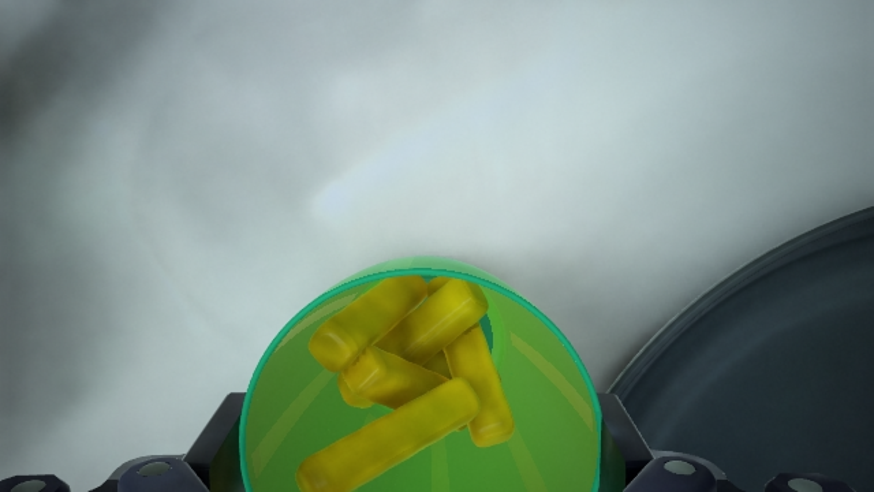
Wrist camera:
Which side of the fingers is the spot at pixel (858, 354) on, and how far over? Answer in cm.

right: 13.2 centimeters

State the up/down offset of the toy chip seen at (393, 294) from the gripper's pointing line in the gripper frame. Answer in cm.

up: 2.4 centimeters

If I want the fingers aimed exactly at the spot at pixel (112, 325), how do I shift them without going forward? Answer in cm.

left: 9.8 centimeters, up: 0.8 centimeters

left/right distance from the fingertips to the toy chip seen at (393, 294)
Answer in cm.

left: 0.9 centimeters

What's the approach distance from the fingertips to the toy chip seen at (393, 294)? Answer in cm.

around 3.0 centimeters

